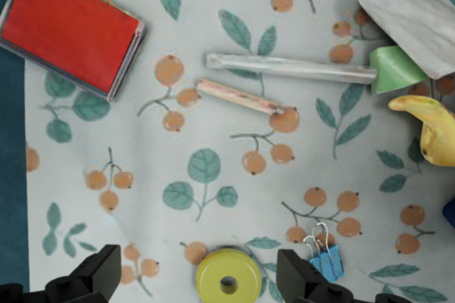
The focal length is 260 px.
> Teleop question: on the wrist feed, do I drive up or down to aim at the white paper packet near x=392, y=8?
up
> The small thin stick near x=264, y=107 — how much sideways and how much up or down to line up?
right: 2.4 inches; up: 3.9 inches
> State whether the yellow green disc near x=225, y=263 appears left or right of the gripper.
right
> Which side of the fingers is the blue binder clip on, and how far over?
right: 5.0 inches
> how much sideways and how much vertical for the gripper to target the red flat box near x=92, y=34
left: 3.9 inches; up: 6.5 inches
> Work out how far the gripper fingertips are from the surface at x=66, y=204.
7.2 inches
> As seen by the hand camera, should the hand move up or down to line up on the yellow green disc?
down
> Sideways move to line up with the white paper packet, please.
right: 6.4 inches
